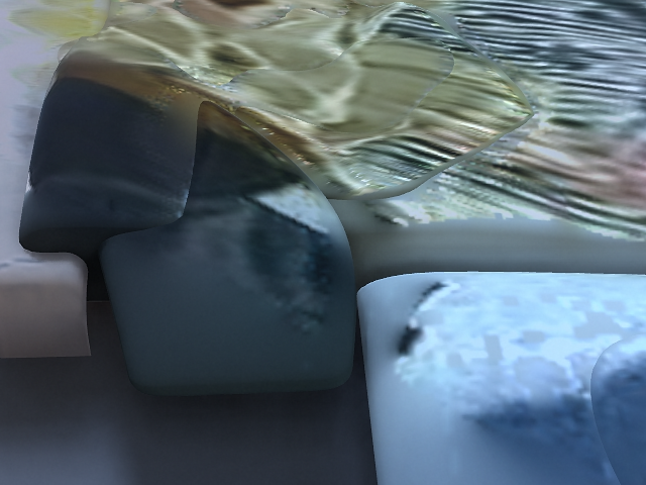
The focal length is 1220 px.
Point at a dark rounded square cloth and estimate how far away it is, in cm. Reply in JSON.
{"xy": [248, 241], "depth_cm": 66.7}
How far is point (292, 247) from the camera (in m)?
0.665
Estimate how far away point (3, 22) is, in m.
0.811
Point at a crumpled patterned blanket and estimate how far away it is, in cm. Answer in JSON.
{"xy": [452, 109], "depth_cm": 75.5}
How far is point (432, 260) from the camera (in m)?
0.698
